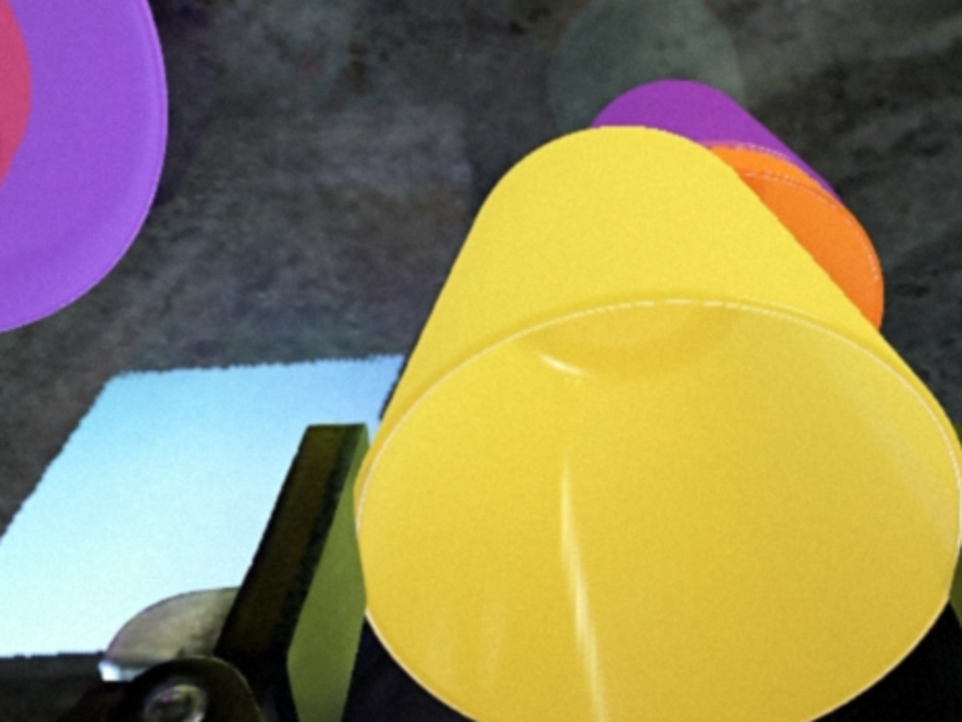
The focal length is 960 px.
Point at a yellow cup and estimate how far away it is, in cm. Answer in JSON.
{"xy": [710, 536], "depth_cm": 16.4}
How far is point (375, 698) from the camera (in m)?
0.32
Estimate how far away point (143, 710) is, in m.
0.08
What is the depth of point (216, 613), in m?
0.10
